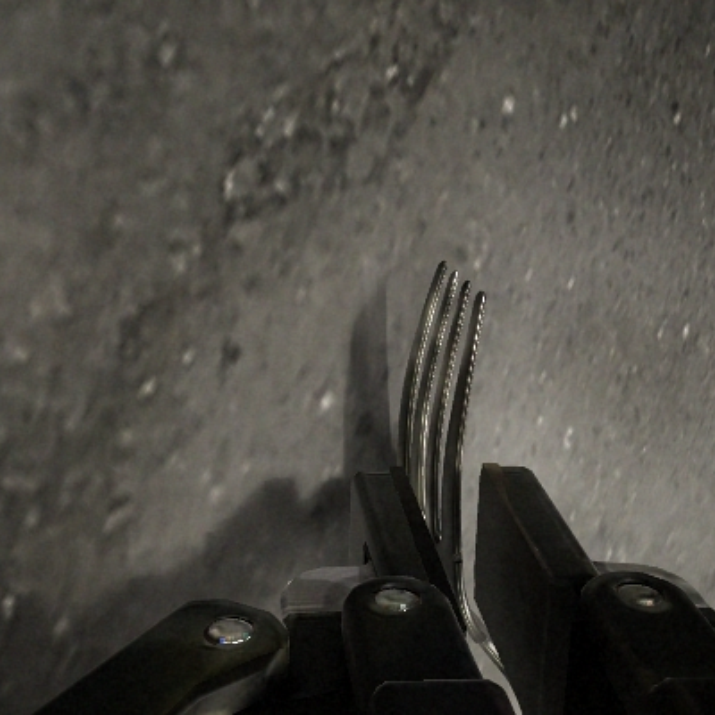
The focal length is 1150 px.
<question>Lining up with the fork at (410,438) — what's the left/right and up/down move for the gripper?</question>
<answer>Left by 0.0cm, then up by 0.4cm</answer>
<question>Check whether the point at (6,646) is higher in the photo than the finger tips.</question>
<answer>No</answer>
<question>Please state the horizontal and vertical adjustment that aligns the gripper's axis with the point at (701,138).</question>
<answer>Right by 7.5cm, then up by 4.6cm</answer>
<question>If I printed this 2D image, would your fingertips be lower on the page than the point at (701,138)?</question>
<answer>Yes</answer>
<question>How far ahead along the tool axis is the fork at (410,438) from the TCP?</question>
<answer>2.5cm</answer>
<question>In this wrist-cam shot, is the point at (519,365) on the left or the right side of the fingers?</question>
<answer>Right</answer>
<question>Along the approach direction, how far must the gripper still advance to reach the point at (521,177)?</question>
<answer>5.8cm</answer>
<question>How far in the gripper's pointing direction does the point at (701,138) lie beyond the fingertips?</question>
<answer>10.1cm</answer>
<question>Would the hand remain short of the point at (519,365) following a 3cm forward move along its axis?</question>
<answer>Yes</answer>
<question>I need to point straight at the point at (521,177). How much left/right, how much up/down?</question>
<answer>Right by 2.4cm, then up by 4.4cm</answer>
